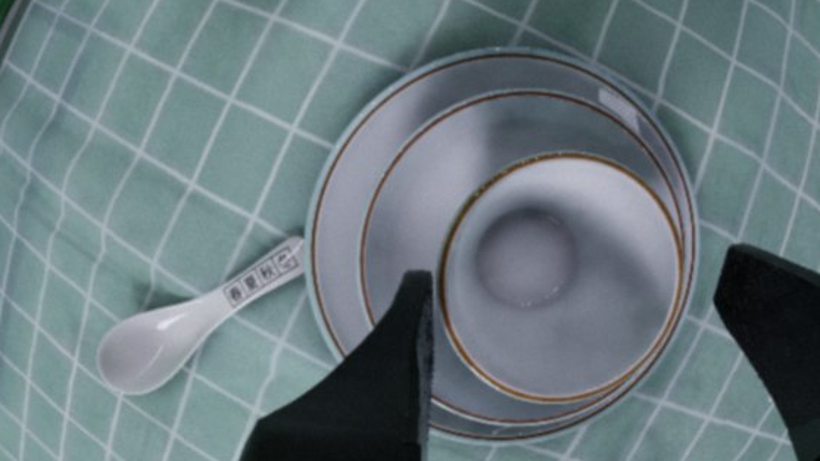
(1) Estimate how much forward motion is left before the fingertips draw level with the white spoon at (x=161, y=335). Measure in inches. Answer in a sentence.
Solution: To be level with the white spoon at (x=161, y=335), the gripper must still advance 2.4 in.
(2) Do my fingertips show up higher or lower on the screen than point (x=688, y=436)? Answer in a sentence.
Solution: In the frame, the fingertips appear higher than point (x=688, y=436).
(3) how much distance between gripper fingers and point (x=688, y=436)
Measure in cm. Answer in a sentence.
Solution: The distance from the fingertips to point (x=688, y=436) is 17.5 cm.
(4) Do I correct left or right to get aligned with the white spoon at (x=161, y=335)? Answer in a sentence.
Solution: The lateral correction needed for the white spoon at (x=161, y=335) is to the left.
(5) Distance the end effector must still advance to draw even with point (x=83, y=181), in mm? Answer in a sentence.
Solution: The fingertips would draw even with point (x=83, y=181) after a forward move of 94 mm.
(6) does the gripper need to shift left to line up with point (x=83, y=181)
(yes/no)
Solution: Yes
